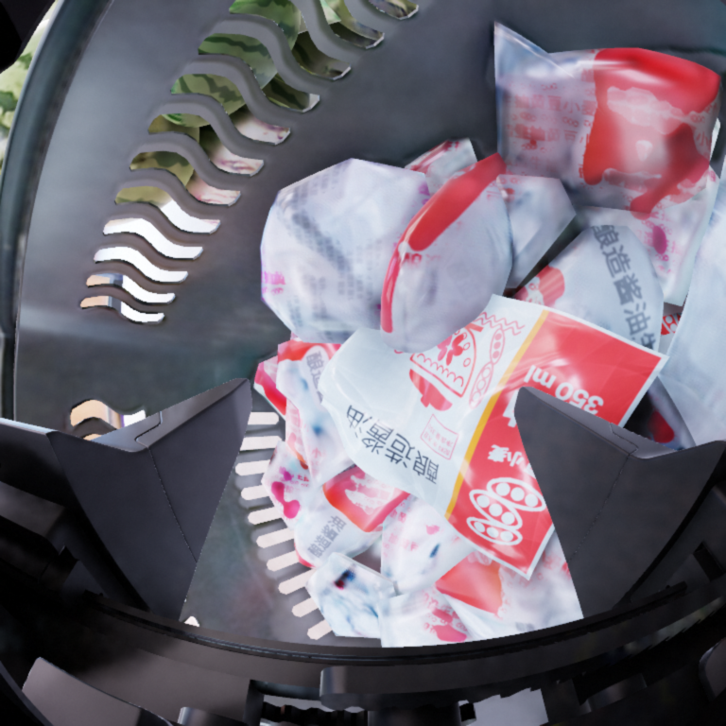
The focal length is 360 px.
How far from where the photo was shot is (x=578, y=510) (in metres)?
0.073

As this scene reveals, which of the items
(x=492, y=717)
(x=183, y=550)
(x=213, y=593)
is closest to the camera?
(x=183, y=550)

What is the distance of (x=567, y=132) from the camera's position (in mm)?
124

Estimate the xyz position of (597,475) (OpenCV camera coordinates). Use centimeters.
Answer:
(5.4, 2.6, 6.8)

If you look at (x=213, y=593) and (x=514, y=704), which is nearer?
(x=514, y=704)

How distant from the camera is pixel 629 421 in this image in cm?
14.1

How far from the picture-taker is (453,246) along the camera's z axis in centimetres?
13.2

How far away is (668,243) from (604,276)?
1.81 inches

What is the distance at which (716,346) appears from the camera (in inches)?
3.37

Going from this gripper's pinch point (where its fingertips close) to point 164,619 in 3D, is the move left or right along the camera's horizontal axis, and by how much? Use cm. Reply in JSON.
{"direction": "left", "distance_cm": 3.6}

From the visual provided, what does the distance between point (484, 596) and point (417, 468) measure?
8.4 centimetres

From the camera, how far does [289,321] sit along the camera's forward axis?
18.6 cm

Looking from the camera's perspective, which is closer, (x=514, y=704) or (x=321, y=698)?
(x=321, y=698)

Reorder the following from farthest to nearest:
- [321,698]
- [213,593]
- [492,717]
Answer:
[213,593]
[492,717]
[321,698]

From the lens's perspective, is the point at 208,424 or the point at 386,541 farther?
the point at 386,541

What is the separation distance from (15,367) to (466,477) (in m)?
0.288

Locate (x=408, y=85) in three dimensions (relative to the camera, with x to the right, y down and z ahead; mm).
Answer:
(22, -136, 138)

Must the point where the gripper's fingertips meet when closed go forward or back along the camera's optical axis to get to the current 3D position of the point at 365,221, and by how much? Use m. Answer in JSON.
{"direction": "forward", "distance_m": 0.046}

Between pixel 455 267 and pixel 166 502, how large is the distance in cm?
12.2

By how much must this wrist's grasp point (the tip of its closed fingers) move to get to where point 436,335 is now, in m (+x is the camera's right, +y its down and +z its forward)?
(0.025, -0.024, 0.044)

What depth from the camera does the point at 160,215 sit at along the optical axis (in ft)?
0.514

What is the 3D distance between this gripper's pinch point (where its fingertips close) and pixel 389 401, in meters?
0.054

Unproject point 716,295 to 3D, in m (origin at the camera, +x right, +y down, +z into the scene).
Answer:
(0.126, -0.024, 0.082)

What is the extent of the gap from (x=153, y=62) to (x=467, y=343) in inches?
7.01

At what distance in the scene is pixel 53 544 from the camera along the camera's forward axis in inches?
1.36

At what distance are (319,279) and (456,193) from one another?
7.6cm

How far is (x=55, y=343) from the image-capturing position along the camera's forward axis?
0.186m
